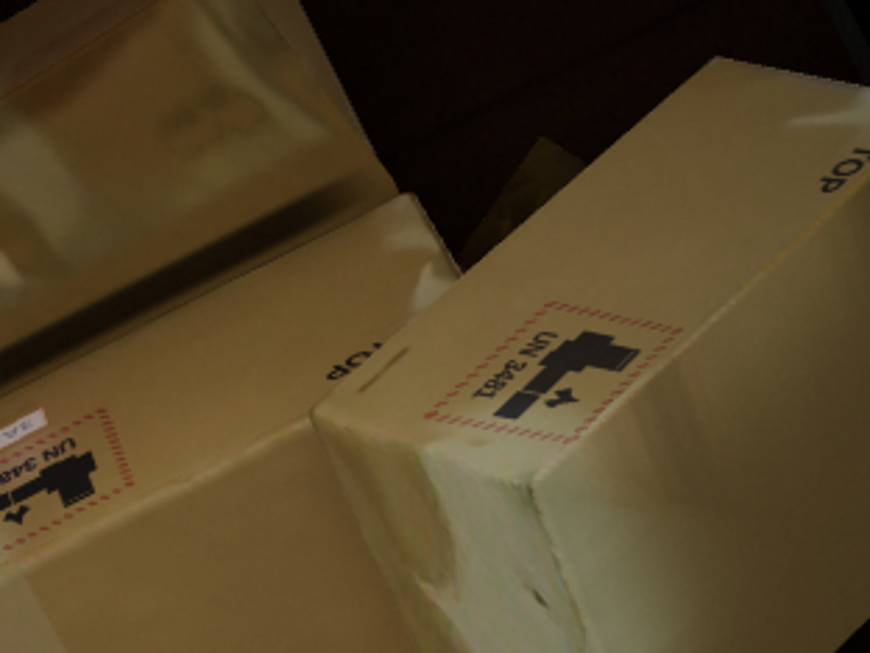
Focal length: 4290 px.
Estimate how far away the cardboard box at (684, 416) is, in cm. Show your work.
Physical span ≈ 26.2 cm
Edges: (519, 226), (864, 622)
Apparent span = √((864 - 519)² + (622 - 226)²) = 525 px
Distance from the camera = focal length × physical span / apparent span = 4290 × 26.2 / 525 = 214.1 cm
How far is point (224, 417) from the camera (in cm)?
219.4
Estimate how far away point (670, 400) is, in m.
2.021
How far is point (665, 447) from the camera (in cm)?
202.5
